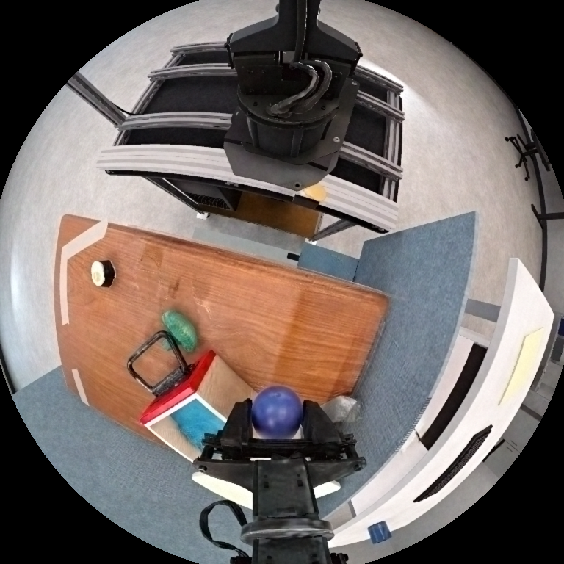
<question>How far are the fingers' ends from the drawer at (216, 386)?</question>
<answer>83 mm</answer>
<question>How far are the fingers' ends from the green toy broccoli?</question>
<answer>141 mm</answer>
